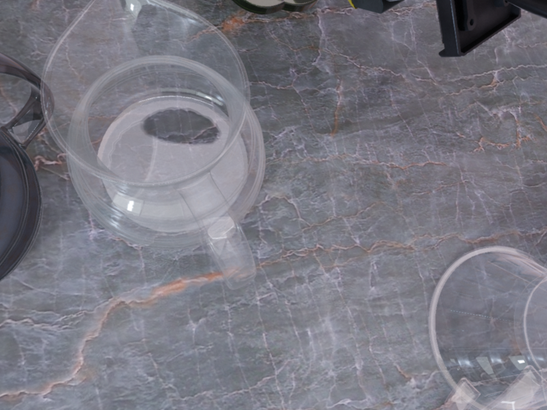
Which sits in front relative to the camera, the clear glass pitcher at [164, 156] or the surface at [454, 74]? clear glass pitcher at [164, 156]
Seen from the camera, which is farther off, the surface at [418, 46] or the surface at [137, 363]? surface at [418, 46]
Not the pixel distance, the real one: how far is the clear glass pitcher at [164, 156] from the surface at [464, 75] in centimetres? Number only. 22.2
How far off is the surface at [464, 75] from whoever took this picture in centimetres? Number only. 29.0
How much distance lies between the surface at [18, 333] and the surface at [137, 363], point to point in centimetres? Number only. 6.5
